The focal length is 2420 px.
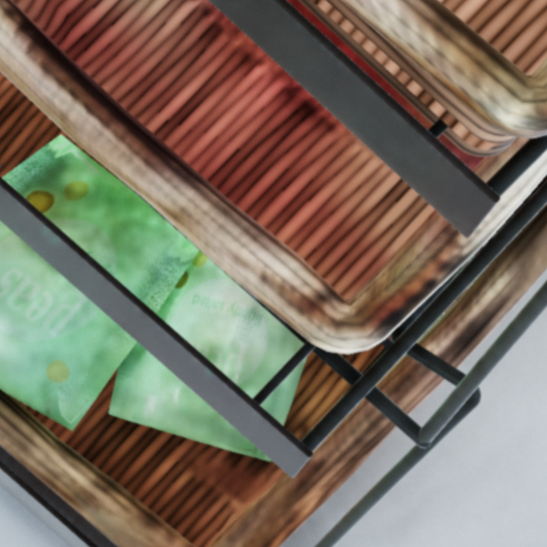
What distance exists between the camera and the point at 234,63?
71.4cm

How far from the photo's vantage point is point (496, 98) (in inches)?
21.63

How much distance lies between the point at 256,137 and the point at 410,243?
64 millimetres

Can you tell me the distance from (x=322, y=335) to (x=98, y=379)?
0.165m

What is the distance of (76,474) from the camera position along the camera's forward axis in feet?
2.685

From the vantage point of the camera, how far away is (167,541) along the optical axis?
81.6 centimetres

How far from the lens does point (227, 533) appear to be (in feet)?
2.679

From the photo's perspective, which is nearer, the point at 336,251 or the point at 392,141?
the point at 392,141

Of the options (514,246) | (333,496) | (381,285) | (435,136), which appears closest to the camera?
(435,136)

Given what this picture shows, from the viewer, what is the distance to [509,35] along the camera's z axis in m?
0.577

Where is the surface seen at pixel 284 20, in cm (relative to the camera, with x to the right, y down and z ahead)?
(0.3, -5.9, 55.8)

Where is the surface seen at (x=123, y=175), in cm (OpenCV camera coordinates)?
(-4.3, -2.8, 68.5)

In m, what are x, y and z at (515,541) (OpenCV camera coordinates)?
(0.087, 0.096, 0.870)

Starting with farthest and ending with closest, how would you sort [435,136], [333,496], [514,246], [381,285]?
[333,496]
[514,246]
[381,285]
[435,136]

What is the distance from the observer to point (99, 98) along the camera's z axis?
0.685 m

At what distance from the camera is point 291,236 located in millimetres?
708

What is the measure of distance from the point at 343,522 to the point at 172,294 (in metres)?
0.100

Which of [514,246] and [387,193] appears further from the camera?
[514,246]

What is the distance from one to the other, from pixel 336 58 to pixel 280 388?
0.291 metres

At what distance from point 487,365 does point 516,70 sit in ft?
0.461

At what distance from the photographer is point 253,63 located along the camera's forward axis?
0.715m

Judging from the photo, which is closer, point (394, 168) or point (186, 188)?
point (394, 168)
